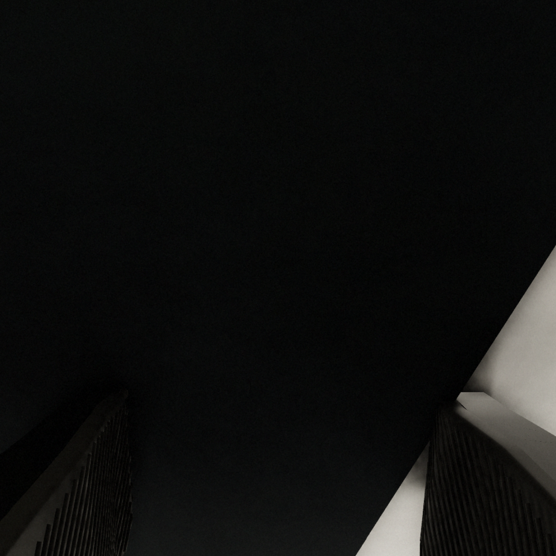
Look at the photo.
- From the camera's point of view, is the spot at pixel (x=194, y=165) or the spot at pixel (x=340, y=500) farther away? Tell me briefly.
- I'd go with the spot at pixel (x=340, y=500).
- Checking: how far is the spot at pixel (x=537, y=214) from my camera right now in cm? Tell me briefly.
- About 6.9 centimetres from the camera.
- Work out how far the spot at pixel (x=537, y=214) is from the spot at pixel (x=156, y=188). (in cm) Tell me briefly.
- It comes to 4.0 centimetres.
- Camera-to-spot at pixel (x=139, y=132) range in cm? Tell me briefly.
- It's 6.9 centimetres away.
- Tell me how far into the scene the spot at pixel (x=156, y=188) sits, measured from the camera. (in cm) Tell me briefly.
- Around 7.2 centimetres.
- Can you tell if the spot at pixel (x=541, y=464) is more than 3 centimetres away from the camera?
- Yes.
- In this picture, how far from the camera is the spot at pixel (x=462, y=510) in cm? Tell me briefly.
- Depth: 7.6 centimetres.
